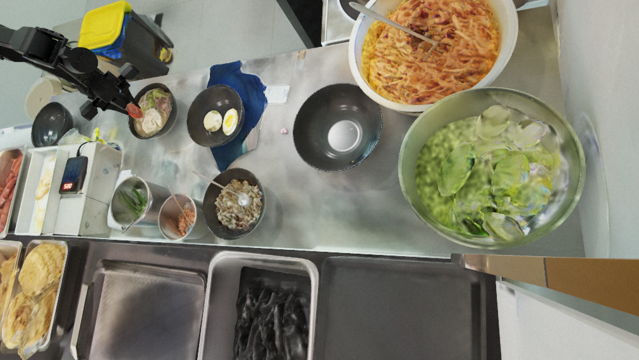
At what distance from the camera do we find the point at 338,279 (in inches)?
24.09

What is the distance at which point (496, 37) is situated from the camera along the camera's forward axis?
727mm

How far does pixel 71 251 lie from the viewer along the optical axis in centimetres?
96.4

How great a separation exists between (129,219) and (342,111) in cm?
74.5

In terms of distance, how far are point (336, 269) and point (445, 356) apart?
229mm

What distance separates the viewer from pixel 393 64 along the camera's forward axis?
78.5cm

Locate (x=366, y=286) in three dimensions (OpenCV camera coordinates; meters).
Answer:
(0.088, 0.198, 0.591)

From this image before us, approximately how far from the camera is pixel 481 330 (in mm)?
505

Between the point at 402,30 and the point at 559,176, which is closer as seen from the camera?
the point at 559,176

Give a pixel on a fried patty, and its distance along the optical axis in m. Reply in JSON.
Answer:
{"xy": [36, 271], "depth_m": 0.938}

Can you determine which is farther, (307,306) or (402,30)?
(402,30)

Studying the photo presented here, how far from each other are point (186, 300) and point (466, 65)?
0.890 m

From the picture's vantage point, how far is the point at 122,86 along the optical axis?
2.860ft

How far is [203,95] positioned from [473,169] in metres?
0.797

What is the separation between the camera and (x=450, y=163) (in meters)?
0.659

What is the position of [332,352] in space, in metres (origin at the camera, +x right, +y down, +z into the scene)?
(0.024, 0.317, 0.587)

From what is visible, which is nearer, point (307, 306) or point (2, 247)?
point (307, 306)

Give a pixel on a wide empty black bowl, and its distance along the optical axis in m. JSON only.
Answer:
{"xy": [355, 123], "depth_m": 0.859}

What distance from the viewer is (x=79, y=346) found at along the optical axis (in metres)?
0.874
